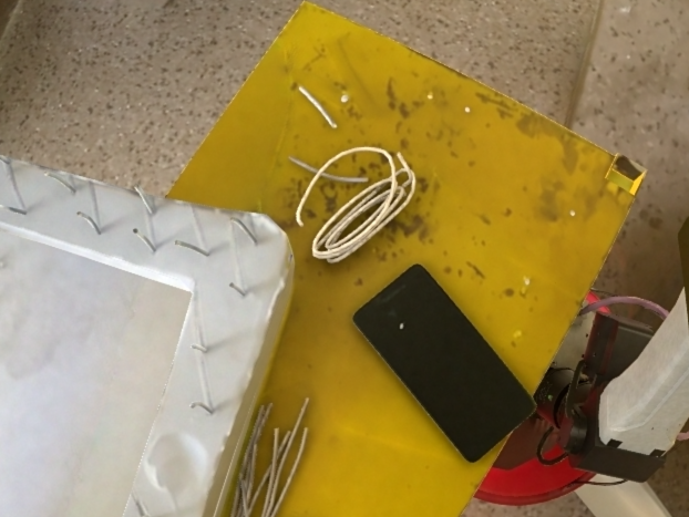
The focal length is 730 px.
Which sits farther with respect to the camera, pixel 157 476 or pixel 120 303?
pixel 120 303

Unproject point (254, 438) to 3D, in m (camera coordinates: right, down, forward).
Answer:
(-0.067, 0.135, 0.530)

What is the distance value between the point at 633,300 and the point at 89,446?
524mm

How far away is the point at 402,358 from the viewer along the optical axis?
0.537 metres

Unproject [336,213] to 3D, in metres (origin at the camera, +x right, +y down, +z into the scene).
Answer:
(-0.006, -0.035, 0.560)

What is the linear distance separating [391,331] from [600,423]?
0.620 ft

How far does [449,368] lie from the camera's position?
21.05 inches

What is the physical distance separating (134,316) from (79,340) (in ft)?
0.155

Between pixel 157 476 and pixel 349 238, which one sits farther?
pixel 349 238

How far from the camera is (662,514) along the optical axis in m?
0.743

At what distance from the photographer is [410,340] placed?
1.771 feet

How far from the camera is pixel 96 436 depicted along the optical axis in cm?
49.9

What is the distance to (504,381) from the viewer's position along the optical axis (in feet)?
1.745

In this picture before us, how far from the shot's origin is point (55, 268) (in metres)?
0.528

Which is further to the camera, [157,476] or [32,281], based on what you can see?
[32,281]

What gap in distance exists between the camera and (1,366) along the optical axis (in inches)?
20.11

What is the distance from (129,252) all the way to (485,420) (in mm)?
288
